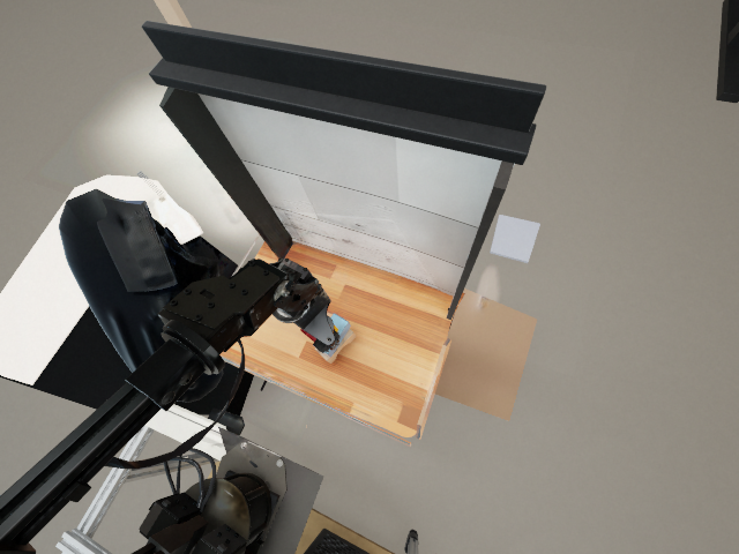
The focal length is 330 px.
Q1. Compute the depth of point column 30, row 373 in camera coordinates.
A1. 66.0 centimeters

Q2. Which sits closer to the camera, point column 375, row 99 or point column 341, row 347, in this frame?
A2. point column 375, row 99

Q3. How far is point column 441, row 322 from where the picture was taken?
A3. 56.3 centimeters

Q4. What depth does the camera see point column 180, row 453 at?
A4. 24.0 centimeters

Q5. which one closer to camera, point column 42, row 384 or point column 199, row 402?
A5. point column 42, row 384

